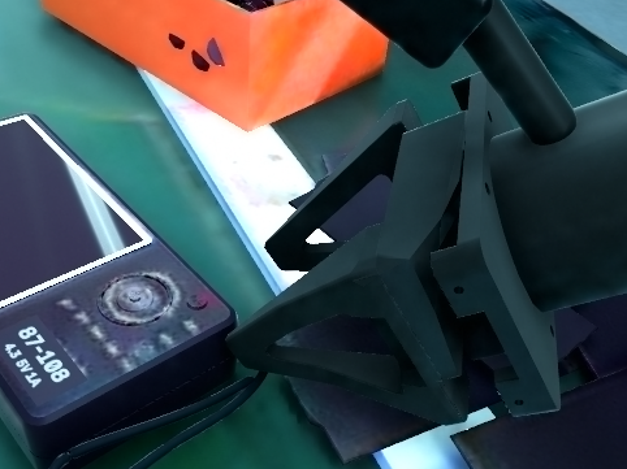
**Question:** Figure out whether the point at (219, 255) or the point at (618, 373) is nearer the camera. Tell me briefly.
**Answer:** The point at (618, 373) is in front.

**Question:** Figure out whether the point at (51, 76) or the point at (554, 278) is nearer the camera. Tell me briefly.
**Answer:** The point at (554, 278) is in front.

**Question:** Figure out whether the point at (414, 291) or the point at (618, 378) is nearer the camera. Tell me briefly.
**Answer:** The point at (414, 291) is in front.

